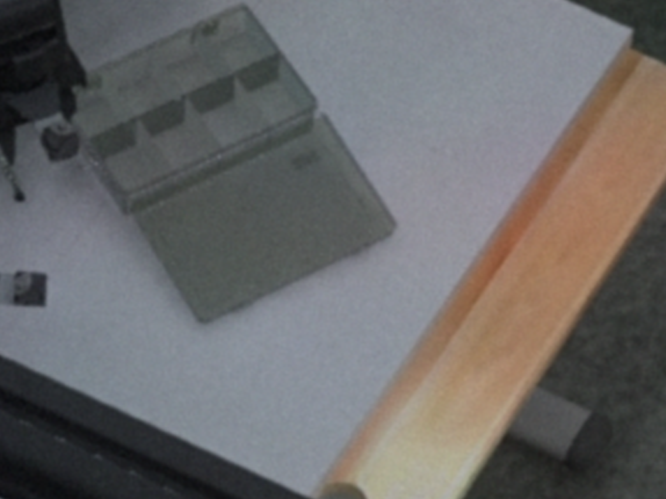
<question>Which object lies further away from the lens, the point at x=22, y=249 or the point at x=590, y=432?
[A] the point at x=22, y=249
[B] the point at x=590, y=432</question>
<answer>B</answer>
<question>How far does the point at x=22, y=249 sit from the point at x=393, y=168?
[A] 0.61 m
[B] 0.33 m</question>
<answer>B</answer>
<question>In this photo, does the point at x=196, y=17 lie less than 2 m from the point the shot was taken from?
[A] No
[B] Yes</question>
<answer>A</answer>
